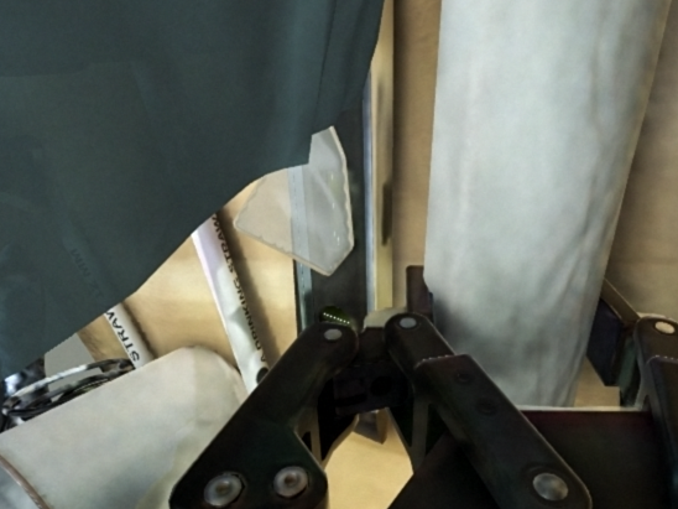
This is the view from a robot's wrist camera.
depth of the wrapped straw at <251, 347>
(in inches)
10.0 in
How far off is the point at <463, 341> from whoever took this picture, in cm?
13.1 cm
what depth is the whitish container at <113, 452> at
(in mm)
232 mm
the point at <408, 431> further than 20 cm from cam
no
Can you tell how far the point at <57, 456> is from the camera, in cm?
22.2 cm
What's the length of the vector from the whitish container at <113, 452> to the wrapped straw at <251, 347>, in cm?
7.7 cm
